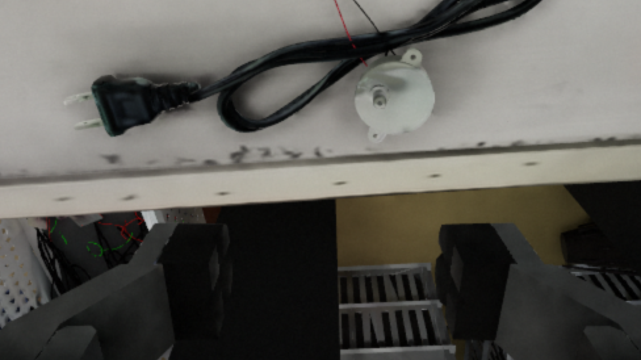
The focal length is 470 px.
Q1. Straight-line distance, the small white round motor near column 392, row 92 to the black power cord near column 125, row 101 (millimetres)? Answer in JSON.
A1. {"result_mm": 123}

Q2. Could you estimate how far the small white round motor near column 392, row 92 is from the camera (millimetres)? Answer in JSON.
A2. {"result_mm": 204}

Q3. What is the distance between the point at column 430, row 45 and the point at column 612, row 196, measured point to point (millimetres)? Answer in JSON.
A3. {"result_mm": 737}

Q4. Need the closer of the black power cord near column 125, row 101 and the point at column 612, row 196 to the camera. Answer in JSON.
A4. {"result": "black power cord near column 125, row 101"}

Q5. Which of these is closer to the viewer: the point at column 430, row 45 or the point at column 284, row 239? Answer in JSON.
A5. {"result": "point at column 430, row 45"}

